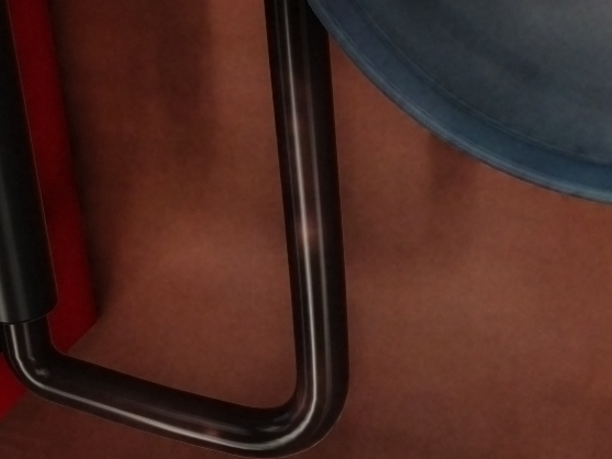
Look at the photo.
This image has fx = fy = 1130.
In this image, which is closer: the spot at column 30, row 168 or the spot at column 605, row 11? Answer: Weighing the spot at column 30, row 168 against the spot at column 605, row 11 for camera distance, the nearer is the spot at column 605, row 11.
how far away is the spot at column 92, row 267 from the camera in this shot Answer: The estimated depth of the spot at column 92, row 267 from the camera is 22.2 centimeters.
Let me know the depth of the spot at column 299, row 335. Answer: The estimated depth of the spot at column 299, row 335 from the camera is 16.2 centimeters.
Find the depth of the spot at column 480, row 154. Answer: Along the camera's viewing axis, the spot at column 480, row 154 is 9.5 centimeters out.
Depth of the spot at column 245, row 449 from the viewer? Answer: The spot at column 245, row 449 lies at roughly 17.2 centimeters from the camera.
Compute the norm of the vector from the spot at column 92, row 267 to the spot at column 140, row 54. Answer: A string stretched from the spot at column 92, row 267 to the spot at column 140, row 54 would measure 4.7 centimeters.
